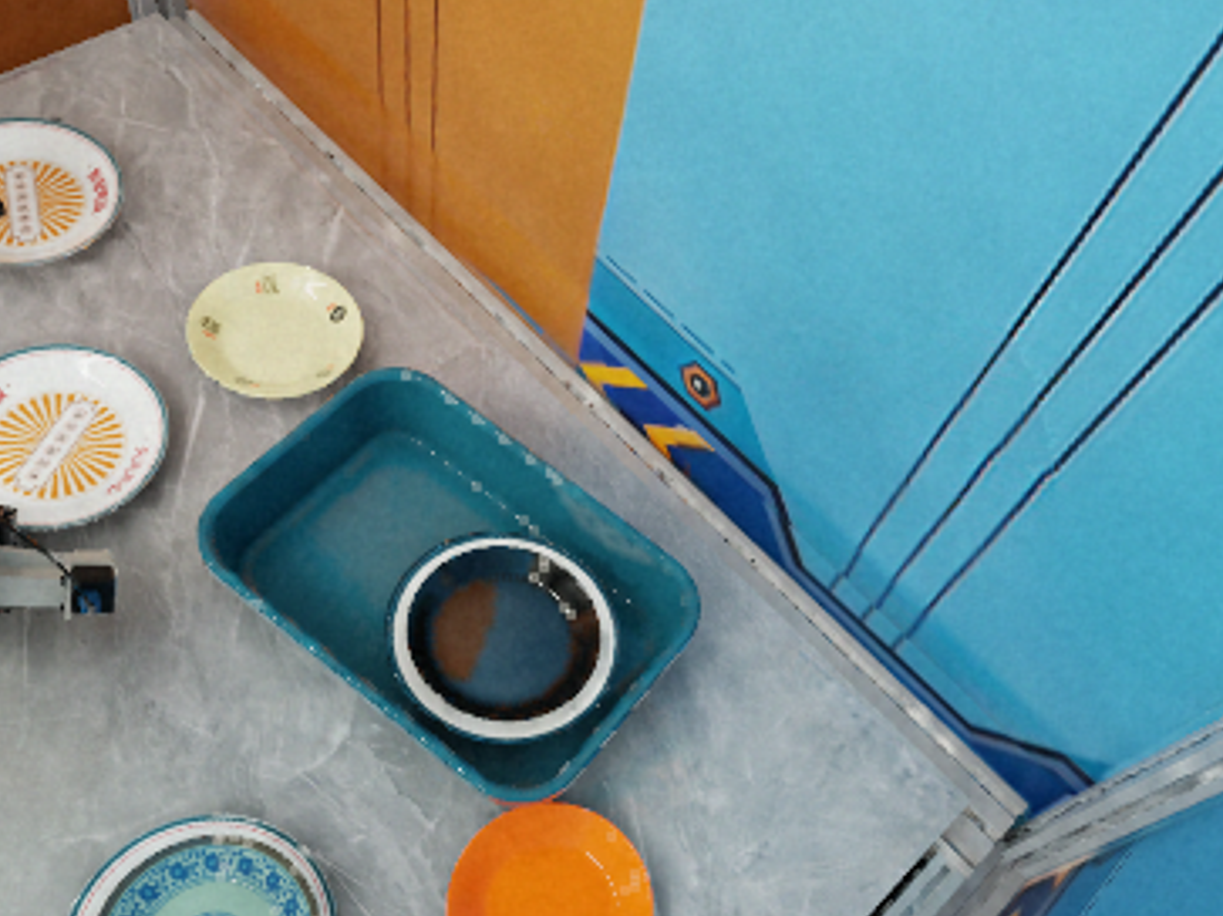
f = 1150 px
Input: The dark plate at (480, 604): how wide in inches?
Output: 5.8 in
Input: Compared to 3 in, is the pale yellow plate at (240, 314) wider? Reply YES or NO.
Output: YES
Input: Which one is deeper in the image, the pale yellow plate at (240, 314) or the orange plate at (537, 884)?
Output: the pale yellow plate
